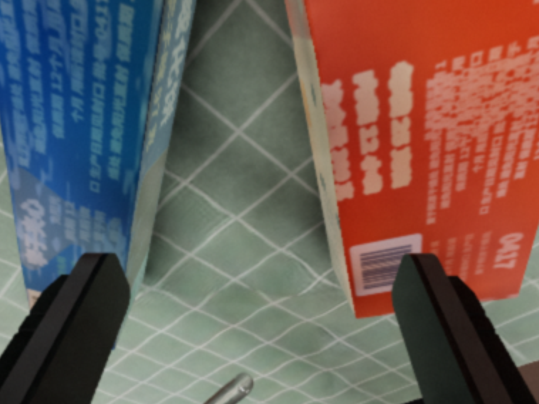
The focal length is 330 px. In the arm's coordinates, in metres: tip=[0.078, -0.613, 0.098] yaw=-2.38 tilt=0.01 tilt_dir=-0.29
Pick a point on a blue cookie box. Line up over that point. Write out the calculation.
Blue cookie box: at (73, 104)
Going straight down, the gripper lands at: (266, 127)
Gap right in the image: about -0.061 m
Gap up in the image: about 0.033 m
Image right, in the arm's axes = (cos(yaw), sin(yaw)) = (cos(-2.38), sin(-2.38)) = (-0.724, -0.690)
Image up, in the arm's axes = (-sin(yaw), cos(yaw)) = (0.690, -0.724)
Move = gap right * image right + gap up * image up = -0.061 * (-0.724, -0.690) + 0.033 * (0.690, -0.724) = (0.067, 0.018) m
New position = tip + move = (0.078, -0.613) + (0.067, 0.018) = (0.145, -0.595) m
Distance to move = sqrt(0.067^2 + 0.018^2) = 0.069 m
Lined up already (within 0.02 m)? 0.069 >= 0.02, so no
